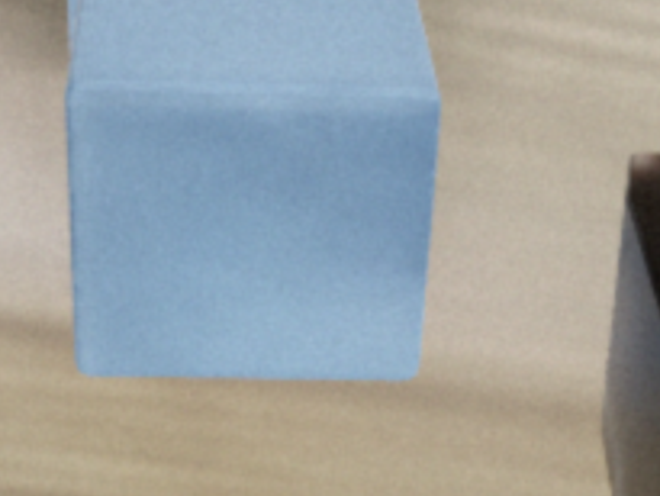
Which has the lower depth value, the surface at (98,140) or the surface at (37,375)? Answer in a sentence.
The surface at (98,140) is in front.
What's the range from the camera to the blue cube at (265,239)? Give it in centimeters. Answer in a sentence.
It's about 14.6 centimetres away.
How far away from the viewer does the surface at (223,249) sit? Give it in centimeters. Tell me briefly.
Close to 14.6 centimetres.
